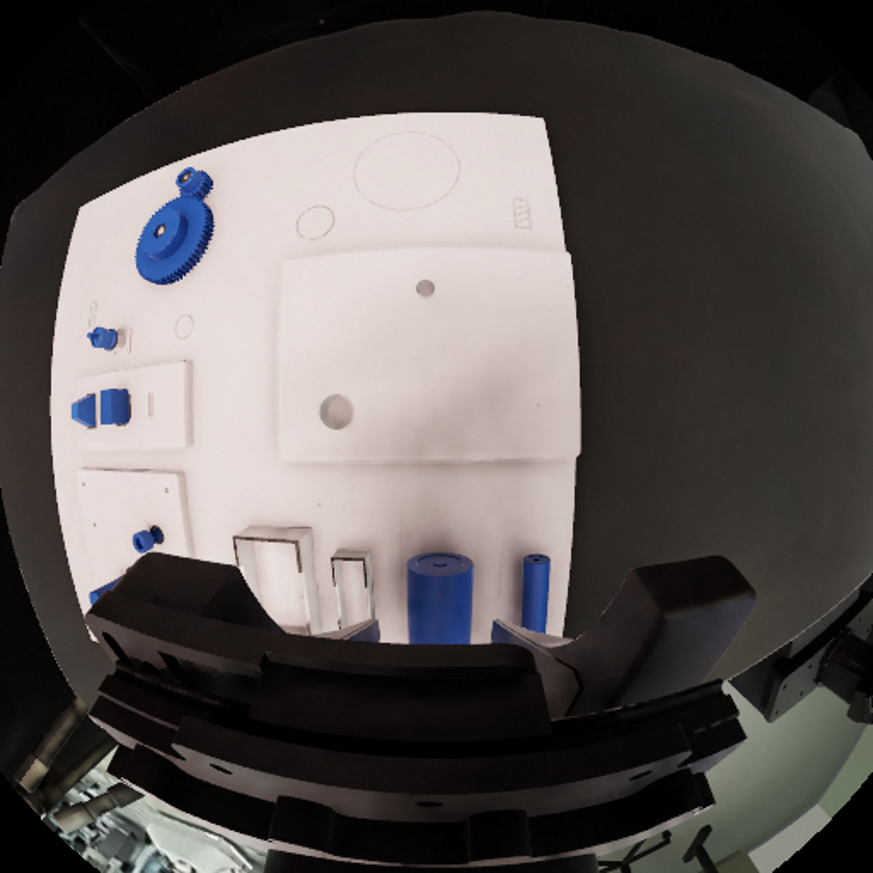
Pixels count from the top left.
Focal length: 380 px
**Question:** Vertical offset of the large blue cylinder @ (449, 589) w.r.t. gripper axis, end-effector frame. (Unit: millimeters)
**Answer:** Approximately 4 millimeters up.

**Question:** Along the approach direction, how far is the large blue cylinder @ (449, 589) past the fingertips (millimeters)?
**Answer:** 20 millimeters from the fingertips.

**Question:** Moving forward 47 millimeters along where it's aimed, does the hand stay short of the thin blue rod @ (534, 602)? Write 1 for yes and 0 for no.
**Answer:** 0

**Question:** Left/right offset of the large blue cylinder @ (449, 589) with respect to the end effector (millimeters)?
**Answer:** About 6 millimeters right.

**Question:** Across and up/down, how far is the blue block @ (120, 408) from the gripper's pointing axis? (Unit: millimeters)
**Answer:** The sideways and vertical offset from the gripper's axis to the blue block @ (120, 408) is 192 millimeters left and 79 millimeters up.

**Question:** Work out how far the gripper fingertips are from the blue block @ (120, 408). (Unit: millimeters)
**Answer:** The fingertips are 217 millimeters from the blue block @ (120, 408).

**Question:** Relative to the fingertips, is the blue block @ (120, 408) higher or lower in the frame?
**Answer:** In the frame, the blue block @ (120, 408) appears higher than the fingertips.

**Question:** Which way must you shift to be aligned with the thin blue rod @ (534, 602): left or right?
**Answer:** Hmm, right.

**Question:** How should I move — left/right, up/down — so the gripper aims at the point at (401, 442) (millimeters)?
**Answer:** 16 millimeters left and 59 millimeters up should do it.

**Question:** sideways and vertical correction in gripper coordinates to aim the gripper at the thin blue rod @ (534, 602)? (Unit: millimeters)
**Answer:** The in-plane displacement from the gripper axis to the thin blue rod @ (534, 602) amounts to 51 millimeters right and 20 millimeters down.

